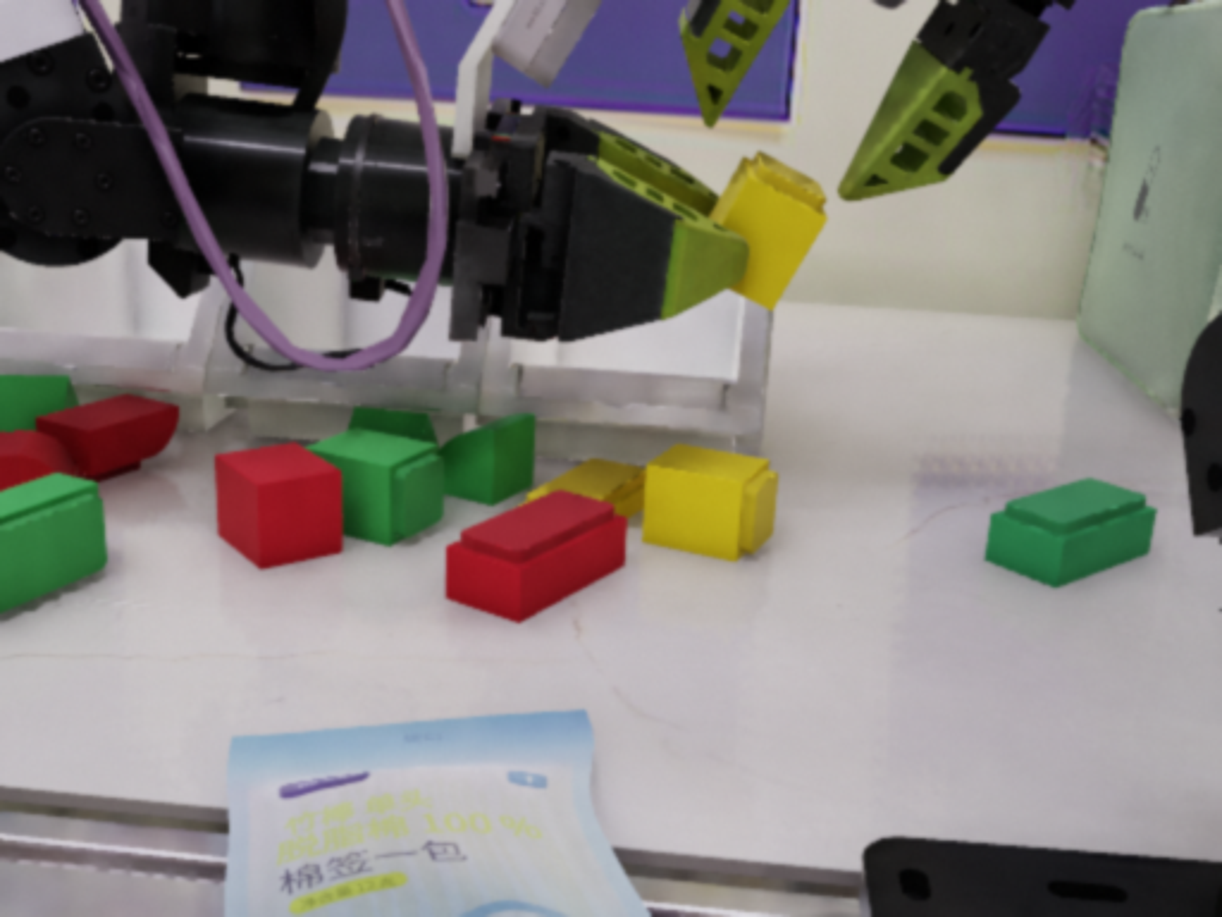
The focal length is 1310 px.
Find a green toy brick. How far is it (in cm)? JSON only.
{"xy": [402, 488], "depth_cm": 48.1}
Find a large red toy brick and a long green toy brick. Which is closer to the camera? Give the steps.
Large red toy brick: pixel (509, 552), depth ≈ 43.0 cm
Long green toy brick: pixel (1072, 526), depth ≈ 48.2 cm
Depths: 43.0 < 48.2
Closer to the camera: large red toy brick
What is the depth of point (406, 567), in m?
0.471
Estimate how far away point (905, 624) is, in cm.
44.5
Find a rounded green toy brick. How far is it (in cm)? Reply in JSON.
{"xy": [471, 474], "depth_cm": 53.6}
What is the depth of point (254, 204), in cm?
44.9
